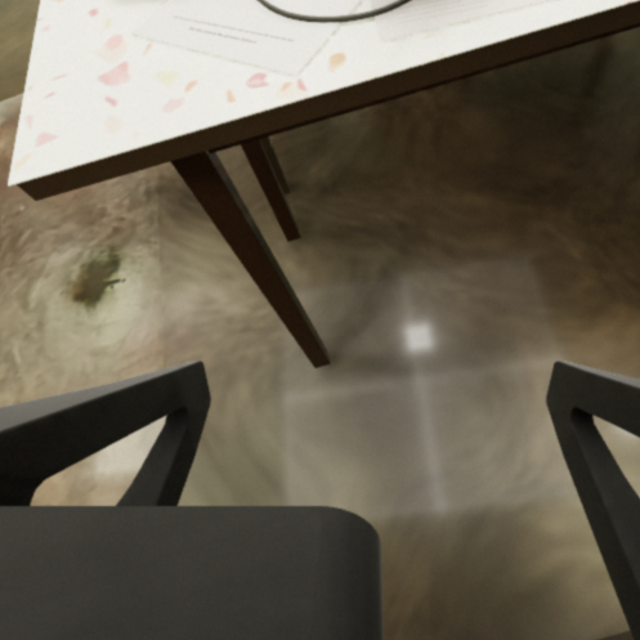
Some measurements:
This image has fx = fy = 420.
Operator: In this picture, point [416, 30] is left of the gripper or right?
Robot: right
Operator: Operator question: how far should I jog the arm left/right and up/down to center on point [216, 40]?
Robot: 14.3 centimeters left / 13.2 centimeters up
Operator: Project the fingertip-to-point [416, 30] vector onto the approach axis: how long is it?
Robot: 33.2 centimeters
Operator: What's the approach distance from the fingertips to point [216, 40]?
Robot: 36.4 centimeters
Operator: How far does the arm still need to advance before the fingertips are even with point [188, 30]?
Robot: 38.5 centimeters
